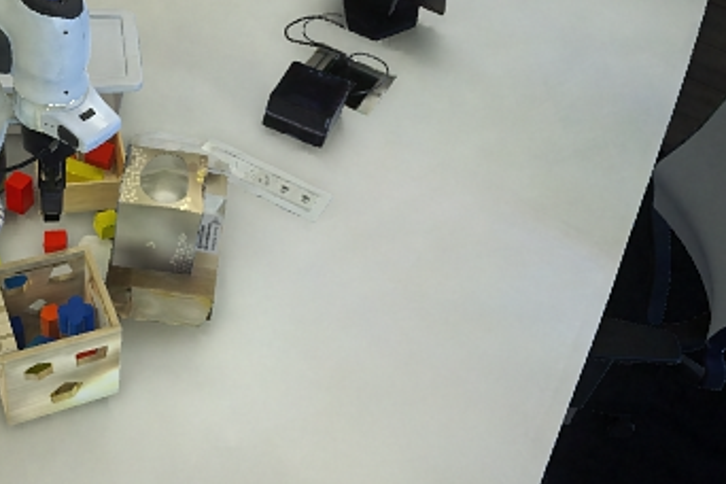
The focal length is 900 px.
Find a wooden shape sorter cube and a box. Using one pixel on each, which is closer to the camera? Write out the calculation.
Wooden shape sorter cube: at (66, 366), depth: about 107.2 cm
Box: at (160, 240), depth: about 121.2 cm
Compare the depths: 107.2 < 121.2
Answer: wooden shape sorter cube
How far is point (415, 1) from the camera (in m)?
1.860
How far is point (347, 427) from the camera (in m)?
1.193
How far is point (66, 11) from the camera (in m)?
0.976
